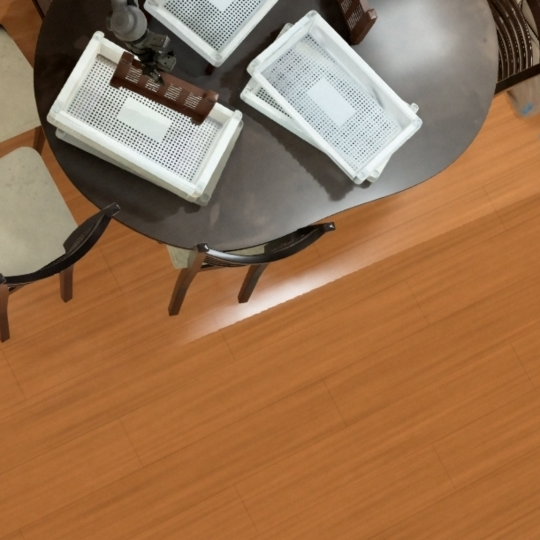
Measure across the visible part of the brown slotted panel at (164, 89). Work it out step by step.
True span ≈ 30.6 cm
Endpoints: (115, 67), (211, 111)
Span in pixels = √((211 - 115)² + (111 - 67)²) = 106 px
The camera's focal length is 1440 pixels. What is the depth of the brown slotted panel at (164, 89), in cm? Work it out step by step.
Distance from the camera = focal length · true span / span in pixels = 1440 · 30.6 / 106 = 415.7 cm
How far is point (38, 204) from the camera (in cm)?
464.8
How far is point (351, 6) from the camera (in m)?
4.657
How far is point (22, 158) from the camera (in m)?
4.678
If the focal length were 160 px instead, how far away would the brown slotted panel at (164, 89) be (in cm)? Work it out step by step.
Distance from the camera = focal length · true span / span in pixels = 160 · 30.6 / 106 = 46.2 cm
